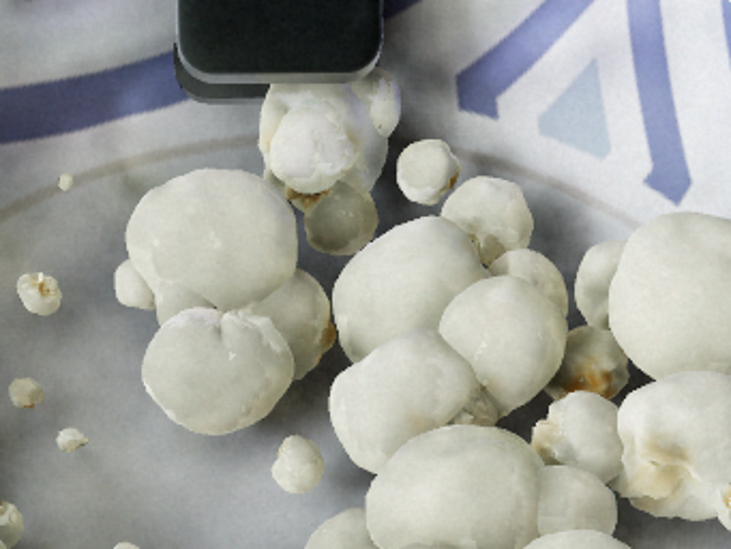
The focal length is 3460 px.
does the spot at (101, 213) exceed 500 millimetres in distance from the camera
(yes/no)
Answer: no
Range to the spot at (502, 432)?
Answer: 340 millimetres
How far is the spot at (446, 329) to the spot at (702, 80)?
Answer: 41 millimetres
